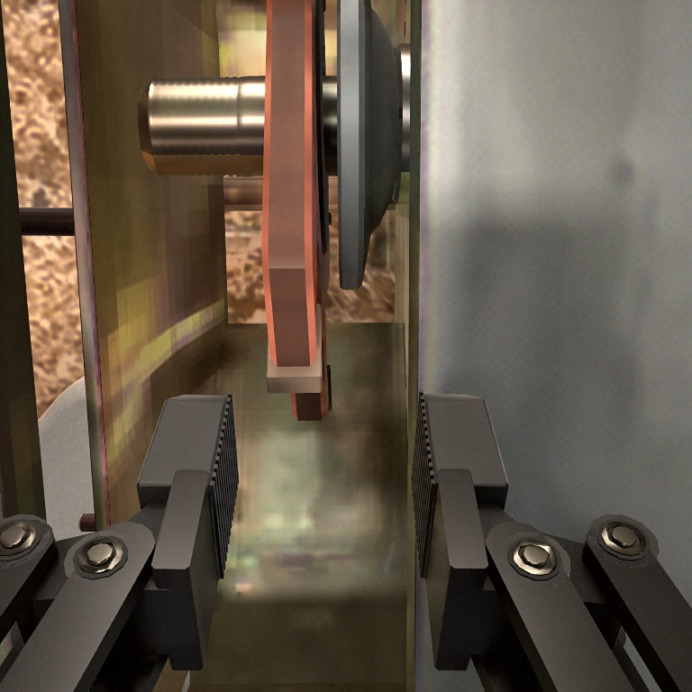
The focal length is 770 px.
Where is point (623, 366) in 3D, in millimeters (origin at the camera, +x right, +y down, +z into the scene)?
(58, 4, 160)

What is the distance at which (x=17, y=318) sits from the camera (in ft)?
0.572

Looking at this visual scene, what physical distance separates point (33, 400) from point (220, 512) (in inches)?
4.12

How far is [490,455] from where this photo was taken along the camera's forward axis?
0.303 ft

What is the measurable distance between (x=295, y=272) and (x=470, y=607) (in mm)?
72

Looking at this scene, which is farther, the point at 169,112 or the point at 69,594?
the point at 169,112

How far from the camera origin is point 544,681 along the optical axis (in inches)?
2.77

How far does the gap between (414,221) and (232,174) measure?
0.203 ft

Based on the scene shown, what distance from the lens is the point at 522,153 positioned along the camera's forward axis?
15.2 centimetres

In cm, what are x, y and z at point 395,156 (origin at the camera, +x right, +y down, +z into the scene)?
(1.2, -4.6, 18.6)

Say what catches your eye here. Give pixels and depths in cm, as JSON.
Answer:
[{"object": "grey disc", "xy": [356, 203], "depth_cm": 16.7}, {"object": "machine spindle", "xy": [205, 141], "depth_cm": 19.0}]

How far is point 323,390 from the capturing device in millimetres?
198

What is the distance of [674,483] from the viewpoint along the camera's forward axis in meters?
0.165

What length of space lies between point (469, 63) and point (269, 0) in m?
0.042

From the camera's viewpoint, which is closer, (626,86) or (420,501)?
(420,501)

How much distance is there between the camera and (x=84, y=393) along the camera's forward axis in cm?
85.7

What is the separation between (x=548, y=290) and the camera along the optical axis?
0.157 m

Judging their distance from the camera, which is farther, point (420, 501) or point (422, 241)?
point (422, 241)
